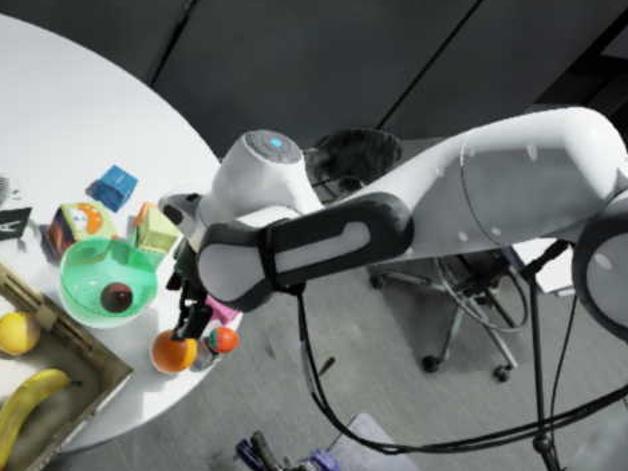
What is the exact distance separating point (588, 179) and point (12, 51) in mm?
1221

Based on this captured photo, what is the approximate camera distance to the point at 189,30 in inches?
74.68

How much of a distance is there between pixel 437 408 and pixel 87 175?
1.688 metres

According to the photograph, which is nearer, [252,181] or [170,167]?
[252,181]

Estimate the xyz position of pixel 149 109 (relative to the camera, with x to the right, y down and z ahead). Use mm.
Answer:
(-374, -287, 1417)

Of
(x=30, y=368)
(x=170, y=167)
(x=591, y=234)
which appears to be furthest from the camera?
(x=170, y=167)

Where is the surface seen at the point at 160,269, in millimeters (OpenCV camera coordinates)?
(-280, 62, 1138)

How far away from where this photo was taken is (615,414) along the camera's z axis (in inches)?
20.77

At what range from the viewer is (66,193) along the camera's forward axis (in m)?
1.136

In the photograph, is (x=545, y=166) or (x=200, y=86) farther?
(x=200, y=86)

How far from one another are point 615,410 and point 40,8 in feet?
5.246

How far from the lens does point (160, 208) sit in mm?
807

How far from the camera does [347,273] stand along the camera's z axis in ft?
8.592

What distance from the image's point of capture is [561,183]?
49.2 cm

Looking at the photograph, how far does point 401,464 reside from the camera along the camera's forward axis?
1.074m

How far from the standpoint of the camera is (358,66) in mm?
2651

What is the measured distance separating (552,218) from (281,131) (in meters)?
2.285

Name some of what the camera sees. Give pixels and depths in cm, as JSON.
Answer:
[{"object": "mushroom toy cube", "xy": [81, 225], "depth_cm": 100.2}, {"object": "chair", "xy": [478, 277], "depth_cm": 259.1}, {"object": "yellow banana", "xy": [23, 392], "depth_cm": 82.4}, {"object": "green bowl", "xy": [129, 264], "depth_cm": 104.1}, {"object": "blue cube", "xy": [111, 182], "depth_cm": 114.0}]
